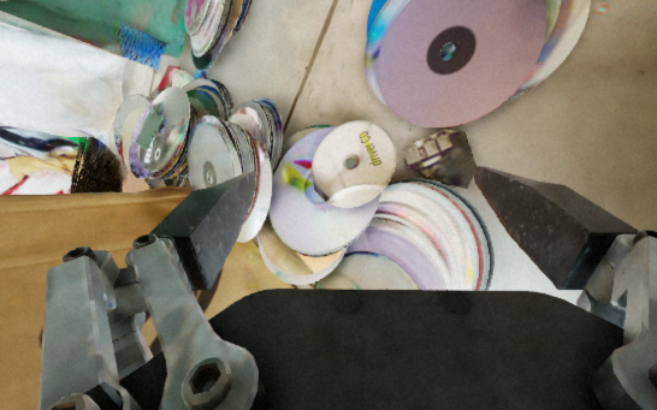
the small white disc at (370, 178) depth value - 22 cm
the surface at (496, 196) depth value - 11 cm
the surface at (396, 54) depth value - 24 cm
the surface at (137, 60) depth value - 36 cm
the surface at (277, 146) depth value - 29 cm
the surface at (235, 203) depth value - 10 cm
